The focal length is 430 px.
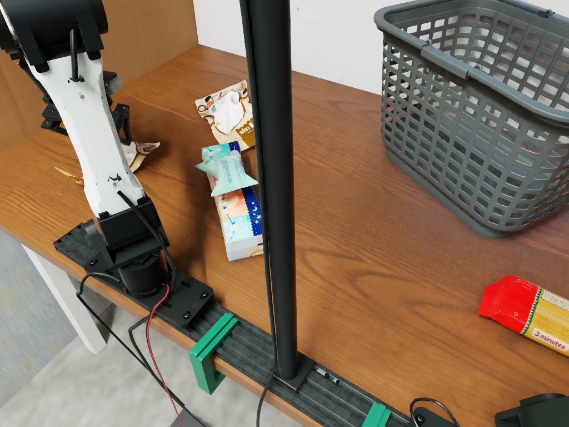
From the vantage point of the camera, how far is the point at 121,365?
135.9cm

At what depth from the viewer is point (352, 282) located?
2.233 feet

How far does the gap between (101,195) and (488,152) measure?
54.8cm

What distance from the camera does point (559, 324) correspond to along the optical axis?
588 millimetres

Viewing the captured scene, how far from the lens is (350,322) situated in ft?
2.059

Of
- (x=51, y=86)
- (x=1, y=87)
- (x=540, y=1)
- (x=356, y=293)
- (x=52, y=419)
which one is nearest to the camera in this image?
(x=51, y=86)

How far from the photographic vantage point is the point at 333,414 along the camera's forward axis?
1.692 feet

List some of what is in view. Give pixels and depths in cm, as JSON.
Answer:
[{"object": "thin black cable", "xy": [267, 273], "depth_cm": 38.5}, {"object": "small teal packet", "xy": [223, 166], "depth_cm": 72.4}, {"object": "dark grey plastic basket", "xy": [473, 190], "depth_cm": 71.1}]

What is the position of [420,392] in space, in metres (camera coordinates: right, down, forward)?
(0.177, 0.232, 0.553)

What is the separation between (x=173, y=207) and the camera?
2.643 feet

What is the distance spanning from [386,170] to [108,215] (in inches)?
22.52

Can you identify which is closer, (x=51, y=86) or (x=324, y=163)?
(x=51, y=86)

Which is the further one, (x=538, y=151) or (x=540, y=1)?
(x=538, y=151)

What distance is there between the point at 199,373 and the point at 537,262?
56.8 cm

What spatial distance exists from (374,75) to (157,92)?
56.8 centimetres

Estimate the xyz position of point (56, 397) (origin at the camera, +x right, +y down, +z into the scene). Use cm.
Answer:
(-68.5, 55.3, 128.6)

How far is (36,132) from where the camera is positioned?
987 mm

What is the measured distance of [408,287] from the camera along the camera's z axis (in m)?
0.673
